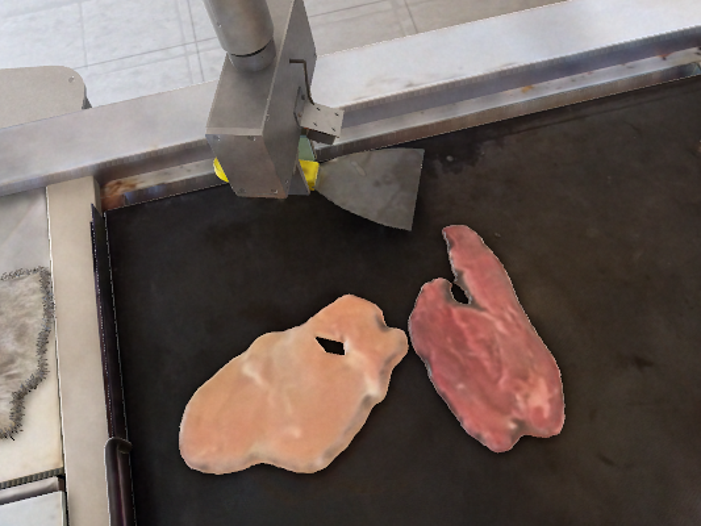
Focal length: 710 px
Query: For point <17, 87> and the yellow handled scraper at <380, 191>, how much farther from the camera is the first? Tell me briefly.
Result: Around 71.6 cm deeper.
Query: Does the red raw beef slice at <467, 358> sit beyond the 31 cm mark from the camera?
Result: yes
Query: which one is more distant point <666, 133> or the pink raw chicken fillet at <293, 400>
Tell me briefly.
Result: Point <666, 133> is further.
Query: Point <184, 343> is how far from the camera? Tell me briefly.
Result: Somewhere near 63.5 cm.
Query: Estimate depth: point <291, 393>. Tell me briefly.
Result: Maybe 60.0 cm.
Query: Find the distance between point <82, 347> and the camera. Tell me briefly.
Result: Somewhere near 63.7 cm.
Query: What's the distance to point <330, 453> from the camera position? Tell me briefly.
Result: I'd say 57.9 cm.
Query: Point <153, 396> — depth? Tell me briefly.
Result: Roughly 61.4 cm.
